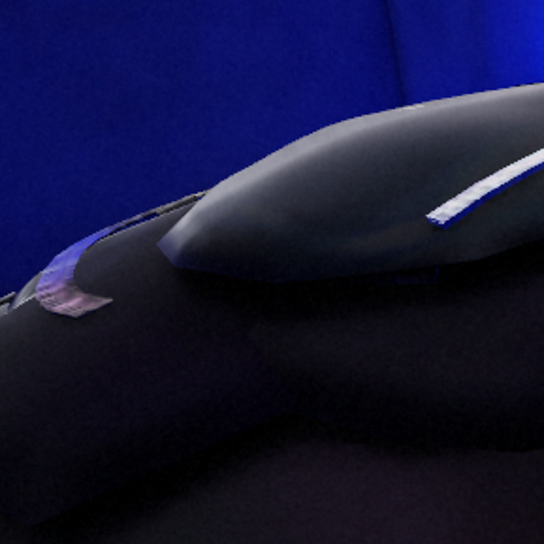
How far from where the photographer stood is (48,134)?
0.293 m

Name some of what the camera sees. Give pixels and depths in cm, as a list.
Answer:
- black fabric (130, 343): 10.1 cm

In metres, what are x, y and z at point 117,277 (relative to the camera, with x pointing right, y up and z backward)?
(-0.046, -0.004, -0.144)

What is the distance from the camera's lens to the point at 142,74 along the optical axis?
0.316m

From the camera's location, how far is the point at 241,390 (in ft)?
0.254

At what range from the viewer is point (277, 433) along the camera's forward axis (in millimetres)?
79

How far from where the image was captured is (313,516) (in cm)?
5.7

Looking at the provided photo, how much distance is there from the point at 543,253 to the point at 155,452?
9.8cm

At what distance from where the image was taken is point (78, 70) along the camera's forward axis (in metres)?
0.296

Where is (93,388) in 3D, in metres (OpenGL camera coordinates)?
(-0.035, -0.027, -0.092)

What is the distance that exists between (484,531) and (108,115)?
0.330 metres

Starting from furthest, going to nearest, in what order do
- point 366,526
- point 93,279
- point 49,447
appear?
point 93,279 > point 49,447 > point 366,526

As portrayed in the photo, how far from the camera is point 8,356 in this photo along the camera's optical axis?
0.122 meters

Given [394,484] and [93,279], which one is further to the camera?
[93,279]

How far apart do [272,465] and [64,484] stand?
3.7cm

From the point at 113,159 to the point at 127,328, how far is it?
23.5cm

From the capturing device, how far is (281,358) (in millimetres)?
80
